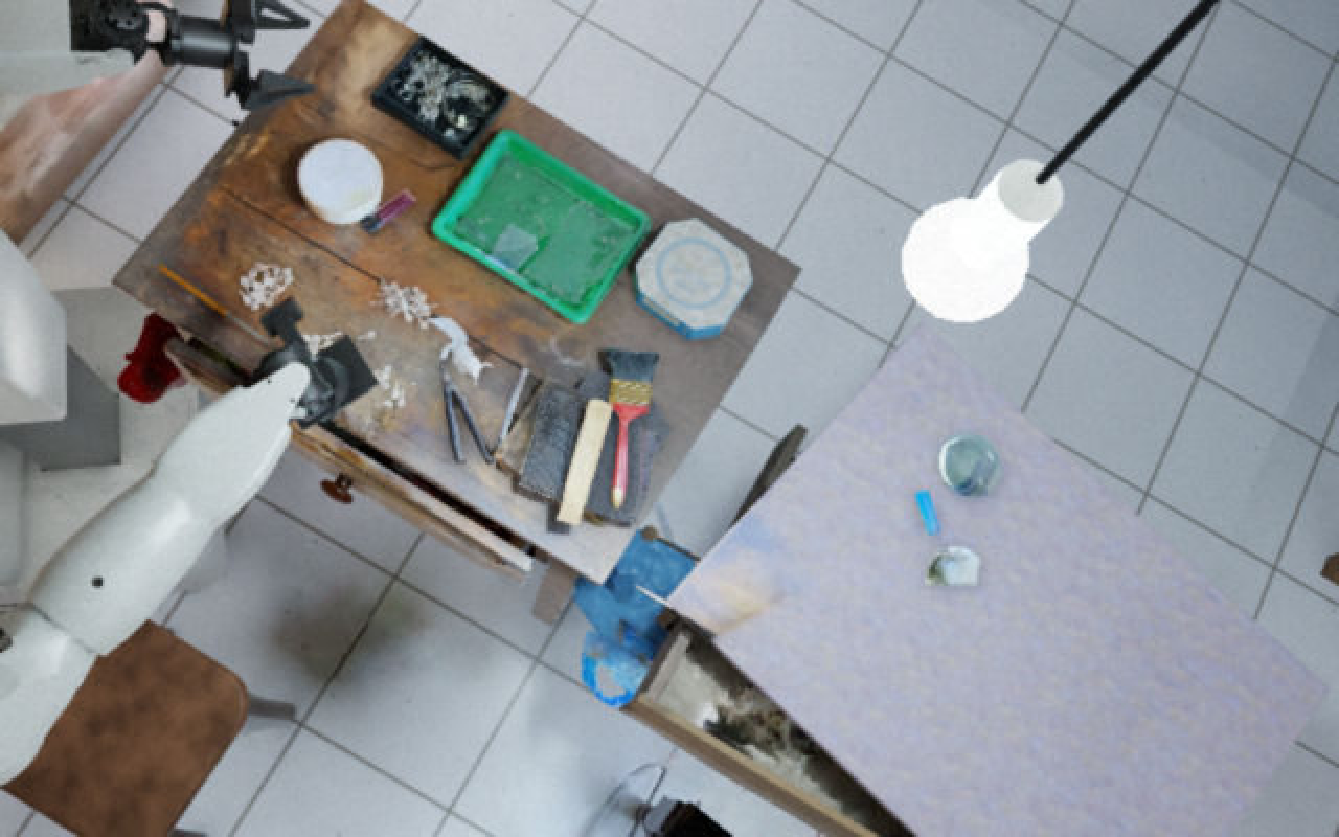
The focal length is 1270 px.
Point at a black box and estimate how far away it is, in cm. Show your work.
Location: (461, 105)
Opposite edges: (393, 67), (487, 129)
Apparent span = √((487 − 393)² + (129 − 67)²) = 113 px
True span ≈ 15.1 cm
Depth = focal length × true span ÷ apparent span = 1270 × 15.1 ÷ 113 = 169.7 cm
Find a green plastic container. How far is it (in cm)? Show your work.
Location: (526, 155)
Opposite edges: (465, 177), (618, 275)
Apparent span = √((618 − 465)² + (275 − 177)²) = 182 px
True span ≈ 23.7 cm
Depth = focal length × true span ÷ apparent span = 1270 × 23.7 ÷ 182 = 165.4 cm
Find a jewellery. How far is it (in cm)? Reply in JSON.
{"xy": [427, 99], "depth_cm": 170.2}
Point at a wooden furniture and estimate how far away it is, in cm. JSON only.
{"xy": [509, 547], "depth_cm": 161.8}
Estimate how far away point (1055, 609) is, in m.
1.644
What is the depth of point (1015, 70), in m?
2.832
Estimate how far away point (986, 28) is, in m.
2.851
